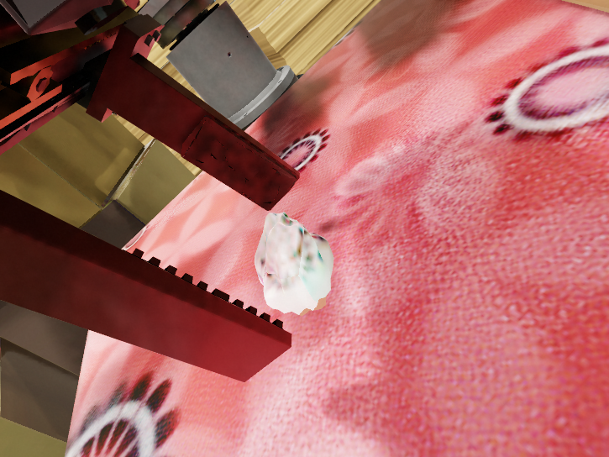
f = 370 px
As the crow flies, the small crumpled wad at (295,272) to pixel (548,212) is 7.7 cm.
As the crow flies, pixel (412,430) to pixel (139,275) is 7.1 cm.
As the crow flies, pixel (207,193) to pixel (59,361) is 68.3 cm.
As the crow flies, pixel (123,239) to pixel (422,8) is 52.4 cm.
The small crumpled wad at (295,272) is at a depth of 12.8 cm.
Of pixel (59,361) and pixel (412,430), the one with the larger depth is pixel (59,361).
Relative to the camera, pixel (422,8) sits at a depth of 29.0 cm.
